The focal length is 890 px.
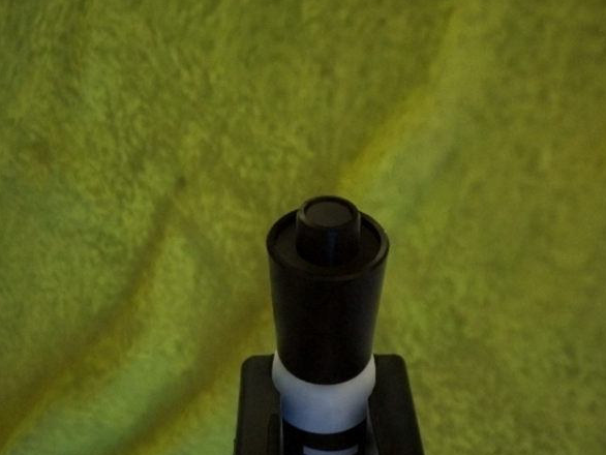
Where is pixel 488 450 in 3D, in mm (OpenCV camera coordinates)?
(48, 57, 233)

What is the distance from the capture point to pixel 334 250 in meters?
0.128

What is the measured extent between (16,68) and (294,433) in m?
0.244

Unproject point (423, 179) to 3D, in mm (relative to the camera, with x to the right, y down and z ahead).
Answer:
(32, -13, 241)

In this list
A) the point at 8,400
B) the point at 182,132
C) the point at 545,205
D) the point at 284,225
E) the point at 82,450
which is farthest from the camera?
the point at 8,400

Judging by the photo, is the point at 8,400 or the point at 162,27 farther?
the point at 8,400

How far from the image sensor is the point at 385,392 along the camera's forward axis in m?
0.146

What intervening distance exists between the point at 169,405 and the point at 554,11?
0.173 m

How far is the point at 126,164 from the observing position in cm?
30.9

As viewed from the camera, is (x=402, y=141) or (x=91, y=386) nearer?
(x=402, y=141)

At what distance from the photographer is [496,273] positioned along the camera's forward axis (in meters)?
0.230

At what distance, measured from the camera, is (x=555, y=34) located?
22.1cm

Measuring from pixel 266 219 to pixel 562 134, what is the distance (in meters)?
0.093

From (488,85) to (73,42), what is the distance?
164 mm

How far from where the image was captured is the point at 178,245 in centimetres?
29.2

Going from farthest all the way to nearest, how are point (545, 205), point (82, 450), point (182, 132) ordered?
point (82, 450) > point (182, 132) > point (545, 205)

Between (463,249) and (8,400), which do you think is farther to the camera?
(8,400)

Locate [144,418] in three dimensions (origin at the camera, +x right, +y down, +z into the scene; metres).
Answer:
(-0.054, 0.065, 0.304)

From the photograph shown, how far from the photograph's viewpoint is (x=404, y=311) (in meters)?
0.246

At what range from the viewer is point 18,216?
1.131 ft

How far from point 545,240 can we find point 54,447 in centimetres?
19.4

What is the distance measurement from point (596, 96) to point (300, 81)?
3.43 inches

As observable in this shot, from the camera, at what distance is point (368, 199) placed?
244 millimetres
